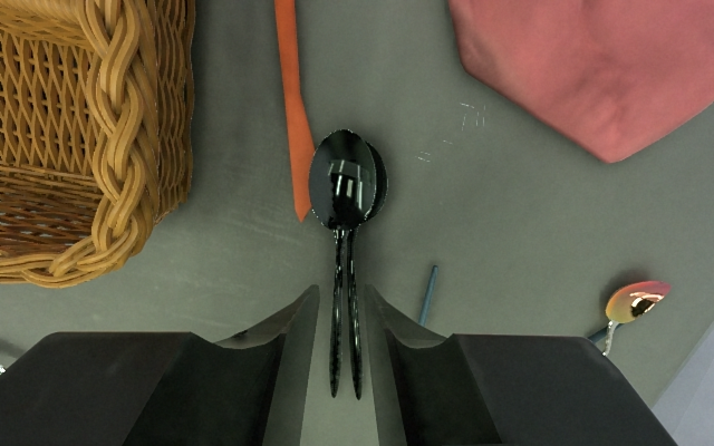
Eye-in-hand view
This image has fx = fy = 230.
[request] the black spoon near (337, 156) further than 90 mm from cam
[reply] Yes.
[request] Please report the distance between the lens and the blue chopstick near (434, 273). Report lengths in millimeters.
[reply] The depth is 156 mm.
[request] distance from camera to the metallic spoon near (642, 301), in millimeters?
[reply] It's roughly 165 mm from the lens.
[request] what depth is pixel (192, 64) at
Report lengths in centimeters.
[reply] It's about 12.4 cm away.
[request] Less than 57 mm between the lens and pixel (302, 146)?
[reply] No.
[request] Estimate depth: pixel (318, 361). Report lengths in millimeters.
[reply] Looks like 179 mm.
